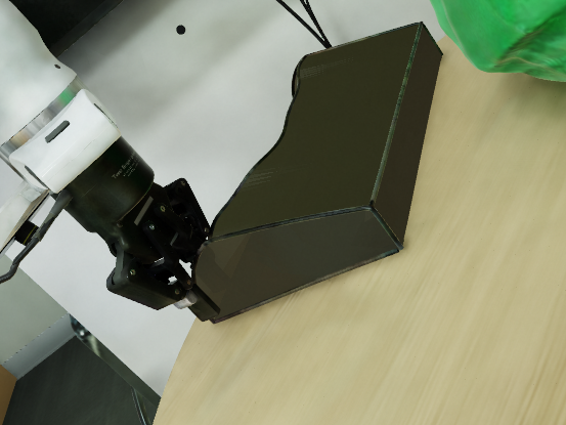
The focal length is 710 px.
<question>Would you say the point at (182, 94) is behind the point at (22, 161), depth-wise, from the camera's view?
[A] No
[B] Yes</question>
<answer>[B] Yes</answer>
<question>How far is the dark desk organizer at (360, 194) from where the picture was taken?
[A] 57 cm
[B] 105 cm
[C] 31 cm
[D] 191 cm</question>
<answer>[A] 57 cm</answer>
<question>What's the distance to the point at (302, 402) from the camera position?
[A] 24 cm
[B] 108 cm
[C] 51 cm
[D] 11 cm</question>
<answer>[C] 51 cm</answer>
<question>Tell me how far into the scene the point at (40, 10) sits, measured from the camera.
[A] 128 cm
[B] 86 cm</question>
<answer>[B] 86 cm</answer>
<question>Tell me the distance from the viewpoint to the point at (351, 356).
[A] 51 cm
[B] 83 cm</question>
<answer>[A] 51 cm</answer>
<question>is the camera less than 60 cm away from the point at (123, 344)
[A] Yes
[B] No</question>
<answer>[B] No</answer>
<question>Range to the point at (490, 192)?
[A] 119 cm
[B] 56 cm</question>
<answer>[B] 56 cm</answer>
